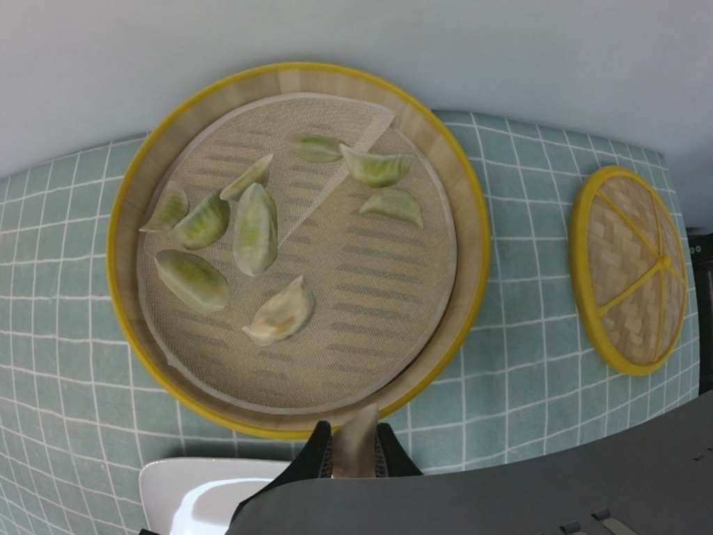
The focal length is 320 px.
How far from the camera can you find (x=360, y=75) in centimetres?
20.7

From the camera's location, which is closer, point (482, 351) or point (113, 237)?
point (113, 237)

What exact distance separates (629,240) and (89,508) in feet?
2.104

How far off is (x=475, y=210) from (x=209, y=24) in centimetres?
22.2

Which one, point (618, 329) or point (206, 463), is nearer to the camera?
point (206, 463)

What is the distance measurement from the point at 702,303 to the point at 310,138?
1.334 metres

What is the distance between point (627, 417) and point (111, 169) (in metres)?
0.631

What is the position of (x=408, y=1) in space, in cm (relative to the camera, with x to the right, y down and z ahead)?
(3.4, -17.4, 15.8)

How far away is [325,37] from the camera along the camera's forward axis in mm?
188

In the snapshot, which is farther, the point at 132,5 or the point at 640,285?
the point at 640,285

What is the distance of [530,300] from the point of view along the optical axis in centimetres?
26.8

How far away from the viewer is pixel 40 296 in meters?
0.216

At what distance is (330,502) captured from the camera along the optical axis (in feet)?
0.076

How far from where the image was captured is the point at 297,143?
0.712ft

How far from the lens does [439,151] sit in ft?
0.736

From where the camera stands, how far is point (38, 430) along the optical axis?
18.9 cm

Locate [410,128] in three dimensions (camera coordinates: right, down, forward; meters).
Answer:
(0.042, -0.109, 0.234)
